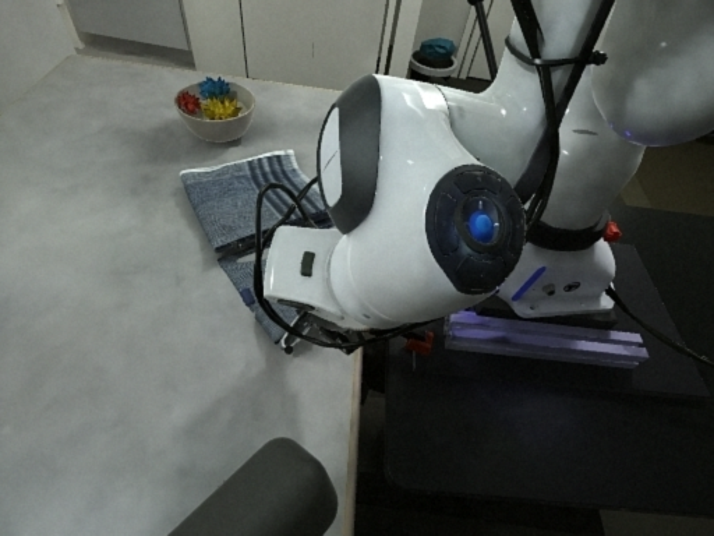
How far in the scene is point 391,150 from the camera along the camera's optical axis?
24.4cm

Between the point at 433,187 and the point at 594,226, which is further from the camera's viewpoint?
the point at 594,226

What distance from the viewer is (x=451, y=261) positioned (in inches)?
8.26

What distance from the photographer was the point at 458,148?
0.237 metres

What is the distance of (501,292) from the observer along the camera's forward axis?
582 millimetres

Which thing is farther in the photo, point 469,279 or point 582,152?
point 582,152

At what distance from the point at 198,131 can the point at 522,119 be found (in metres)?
0.659

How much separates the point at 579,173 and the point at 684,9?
6.84 inches

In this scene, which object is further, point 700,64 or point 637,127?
point 637,127

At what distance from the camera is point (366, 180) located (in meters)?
0.250

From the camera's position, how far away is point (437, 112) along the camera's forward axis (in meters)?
0.260

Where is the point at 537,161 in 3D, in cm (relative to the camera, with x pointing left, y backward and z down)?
(-13.5, -29.9, -8.0)

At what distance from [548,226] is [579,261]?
85 millimetres

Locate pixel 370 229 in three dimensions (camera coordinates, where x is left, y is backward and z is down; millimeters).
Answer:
(-8, -254, -24)

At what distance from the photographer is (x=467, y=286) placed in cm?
21.7

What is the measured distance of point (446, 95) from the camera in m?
0.276

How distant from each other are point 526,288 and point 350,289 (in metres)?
0.350
